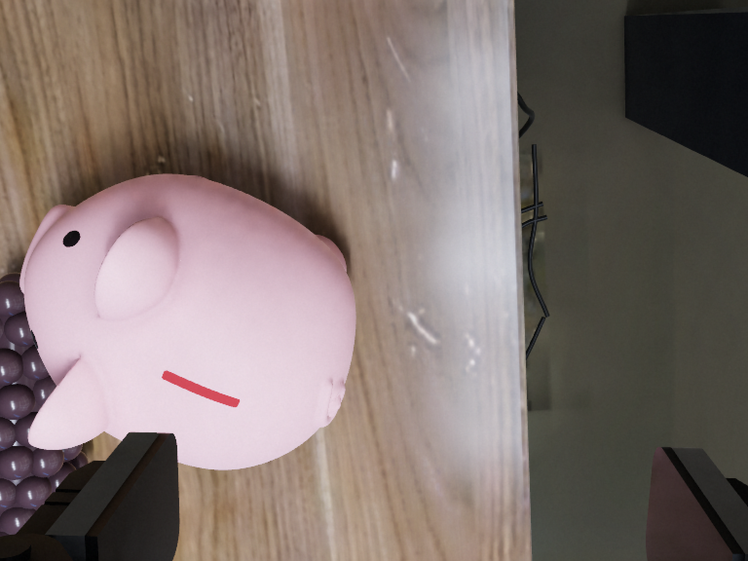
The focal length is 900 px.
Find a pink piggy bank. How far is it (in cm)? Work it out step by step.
Position in the image: (187, 355)
Edge pixels: (24, 300), (354, 340)
Size in the image = √((354 - 24)² + (340 - 300)²) = 332 px
Actual size ≈ 13.4 cm
Distance = focal length × actual size / size in the image = 900 × 13.4 / 332 = 36.3 cm
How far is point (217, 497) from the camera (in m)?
0.49
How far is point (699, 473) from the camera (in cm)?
13.6
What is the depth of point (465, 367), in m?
0.47
